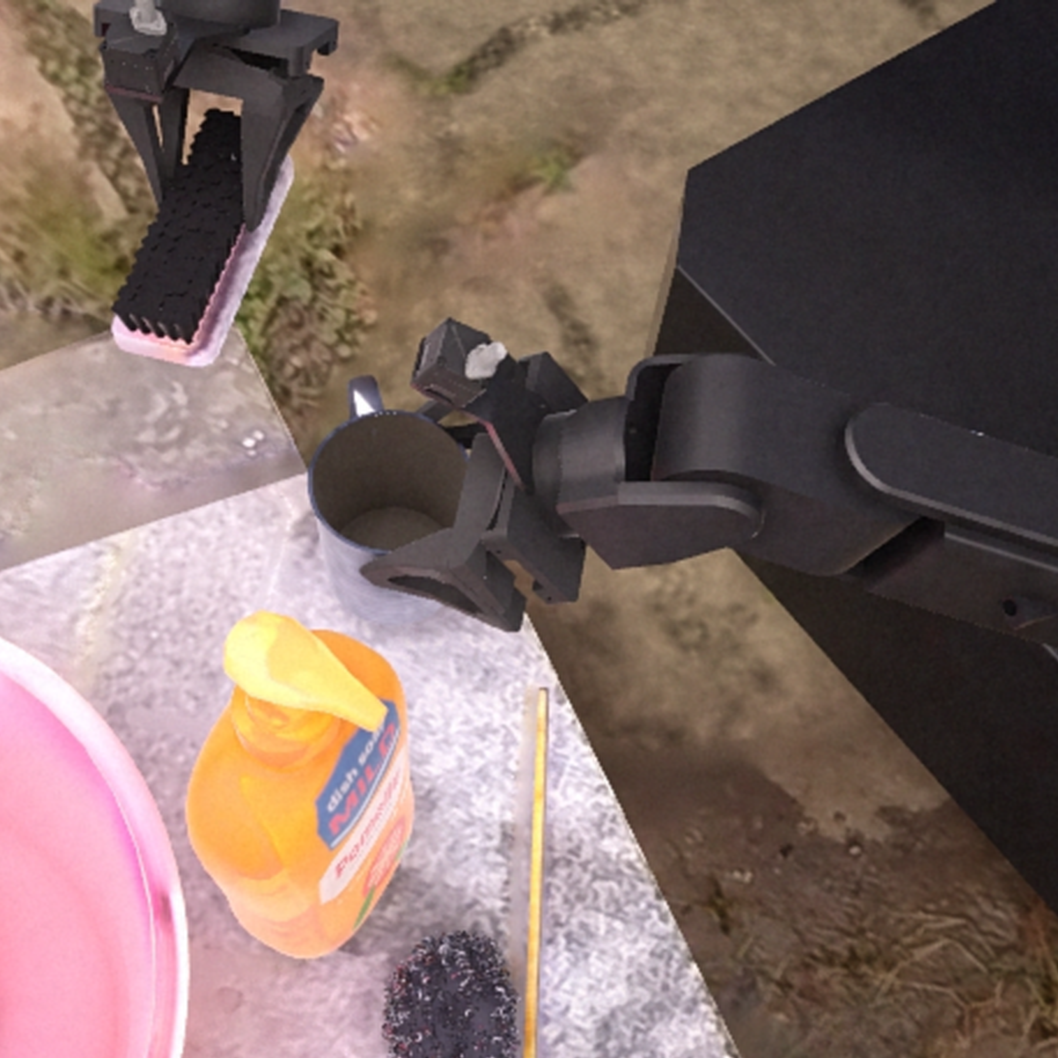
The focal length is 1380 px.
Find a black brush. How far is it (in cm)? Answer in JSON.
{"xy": [167, 285], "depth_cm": 66.5}
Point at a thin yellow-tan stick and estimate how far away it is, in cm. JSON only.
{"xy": [542, 737], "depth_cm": 71.0}
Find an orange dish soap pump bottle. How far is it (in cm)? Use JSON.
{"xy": [325, 820], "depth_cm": 50.7}
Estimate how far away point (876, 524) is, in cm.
56.1
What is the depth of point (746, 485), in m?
0.555
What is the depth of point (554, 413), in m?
0.636
